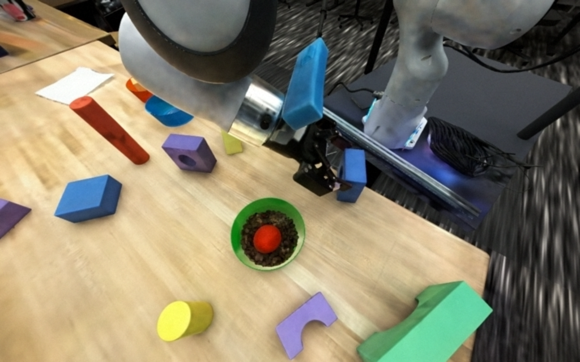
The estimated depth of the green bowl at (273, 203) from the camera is 34.6 centimeters.
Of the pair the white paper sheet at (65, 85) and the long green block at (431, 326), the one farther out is the white paper sheet.
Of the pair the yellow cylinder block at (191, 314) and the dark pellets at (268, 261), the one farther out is the dark pellets.
